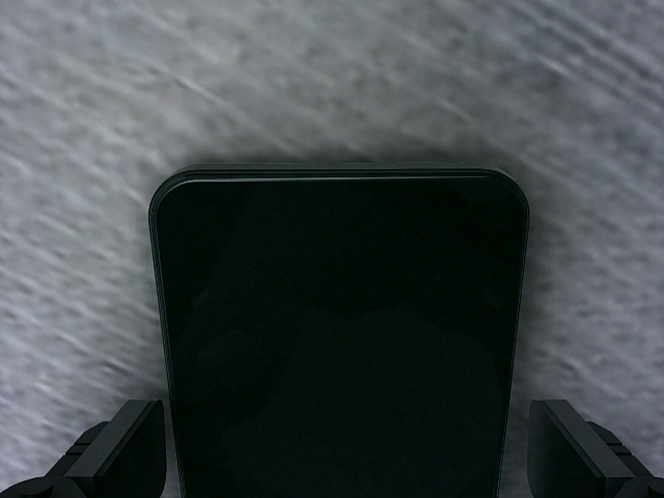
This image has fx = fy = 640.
### From the camera, how far is the point at 2,380?
[1] 50.8 cm
[2] 22.6 cm
[3] 33.9 cm
[4] 15.1 cm
[4]

### Can you tell how far the point at 631,384 is from the camera?
[1] 15.0 cm
[2] 26.4 cm
[3] 8.5 cm
[1]

### The point at 241,108 is how far from the point at 2,380?
[1] 4.2 cm
[2] 2.0 cm
[3] 1.0 cm
[4] 8.7 cm
[4]

### How far from the camera would you say the point at 353,248 is?
[1] 20.2 cm
[2] 8.0 cm
[3] 32.0 cm
[4] 12.7 cm
[4]

